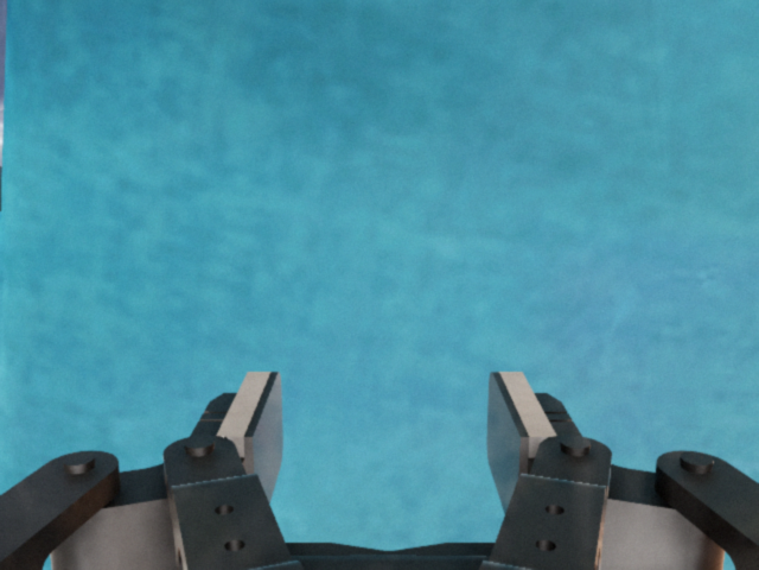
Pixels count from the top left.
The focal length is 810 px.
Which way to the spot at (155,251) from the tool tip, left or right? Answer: left
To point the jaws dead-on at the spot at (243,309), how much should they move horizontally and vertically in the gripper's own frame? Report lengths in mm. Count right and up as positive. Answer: -69, -37
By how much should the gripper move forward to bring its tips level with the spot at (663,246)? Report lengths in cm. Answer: 22.3
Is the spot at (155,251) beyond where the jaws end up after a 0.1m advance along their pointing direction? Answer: yes
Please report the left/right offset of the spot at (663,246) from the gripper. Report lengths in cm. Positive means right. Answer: +13.8
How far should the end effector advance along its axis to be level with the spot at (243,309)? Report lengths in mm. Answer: 222
